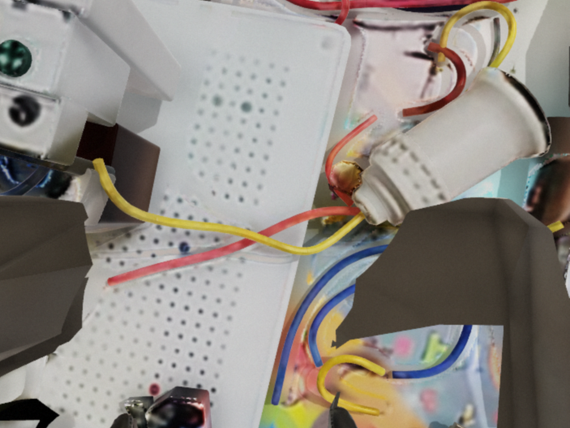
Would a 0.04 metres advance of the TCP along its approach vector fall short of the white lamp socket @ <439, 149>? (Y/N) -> Y
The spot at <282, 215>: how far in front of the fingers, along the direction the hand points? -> Roughly 0.085 metres
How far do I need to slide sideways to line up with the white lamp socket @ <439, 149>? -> Right by 0.069 metres
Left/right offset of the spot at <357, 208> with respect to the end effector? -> Right by 0.045 metres
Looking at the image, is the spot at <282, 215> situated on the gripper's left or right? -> Right
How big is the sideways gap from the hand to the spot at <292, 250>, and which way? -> Right by 0.018 metres
